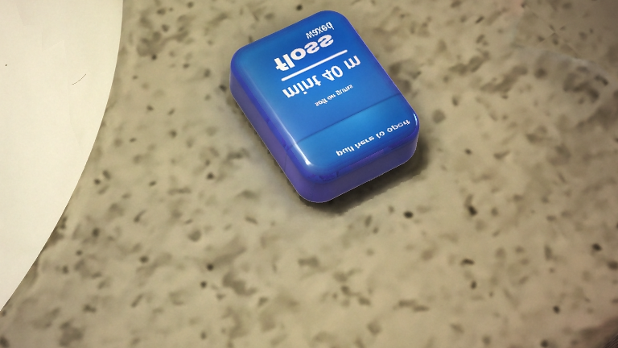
how far the spot at (123, 298) from the blue floss box at pixel (313, 67)
3.5 inches

Could you tell me how far apart the spot at (75, 305) and the spot at (608, 301) really are?
6.0 inches

Find the distance between the blue floss box at pixel (313, 67) and the camera.
17.0 inches

the depth at the spot at (312, 39)?
17.2 inches

